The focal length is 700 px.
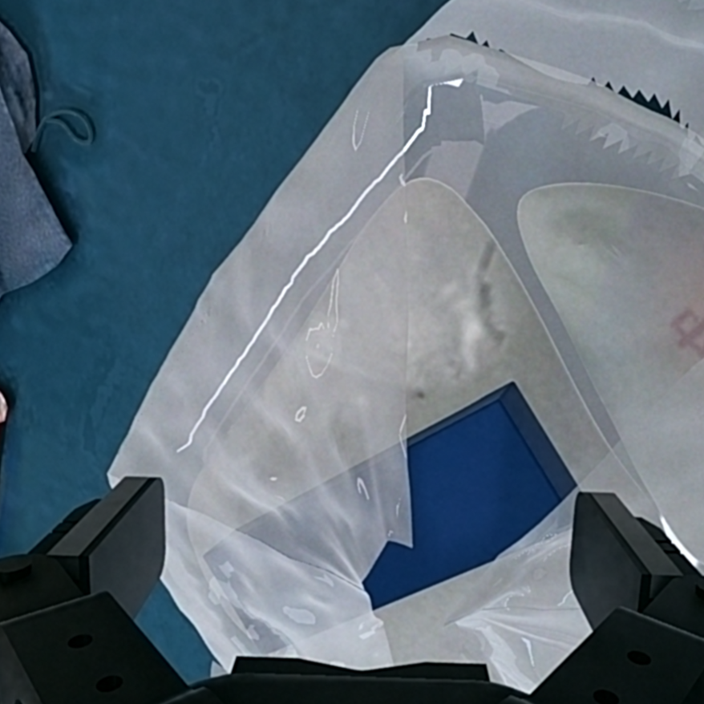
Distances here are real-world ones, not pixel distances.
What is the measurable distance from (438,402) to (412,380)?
1.4 centimetres

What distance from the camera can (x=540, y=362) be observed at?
10.52 inches

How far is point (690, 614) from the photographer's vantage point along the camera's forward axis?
0.09 m

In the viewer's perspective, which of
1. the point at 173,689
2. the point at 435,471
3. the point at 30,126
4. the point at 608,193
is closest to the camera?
the point at 173,689

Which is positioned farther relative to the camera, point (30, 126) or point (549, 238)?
point (30, 126)

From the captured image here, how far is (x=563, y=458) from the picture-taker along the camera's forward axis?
269mm

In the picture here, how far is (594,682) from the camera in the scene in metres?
0.07

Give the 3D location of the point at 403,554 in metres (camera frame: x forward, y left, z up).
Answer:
(0.266, -0.020, -0.077)

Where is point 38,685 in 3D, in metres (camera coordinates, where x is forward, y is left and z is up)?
(0.071, 0.031, -0.033)

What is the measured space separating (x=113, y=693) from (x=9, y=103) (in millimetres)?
403

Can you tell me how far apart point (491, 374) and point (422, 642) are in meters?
0.12

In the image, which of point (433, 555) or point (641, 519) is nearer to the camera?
point (641, 519)

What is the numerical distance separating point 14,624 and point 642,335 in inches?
7.79

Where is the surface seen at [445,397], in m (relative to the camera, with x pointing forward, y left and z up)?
(0.269, -0.037, -0.017)

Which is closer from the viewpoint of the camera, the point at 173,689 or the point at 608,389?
the point at 173,689

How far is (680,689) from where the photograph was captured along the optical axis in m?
0.07

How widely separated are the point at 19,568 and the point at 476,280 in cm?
19.4

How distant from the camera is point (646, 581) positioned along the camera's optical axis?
107 millimetres

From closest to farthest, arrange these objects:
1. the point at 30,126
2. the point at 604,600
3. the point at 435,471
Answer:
the point at 604,600
the point at 435,471
the point at 30,126

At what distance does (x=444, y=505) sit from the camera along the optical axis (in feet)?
0.83

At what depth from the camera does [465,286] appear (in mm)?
261

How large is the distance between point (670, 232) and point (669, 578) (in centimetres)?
14.5

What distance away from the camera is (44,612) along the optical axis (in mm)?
84
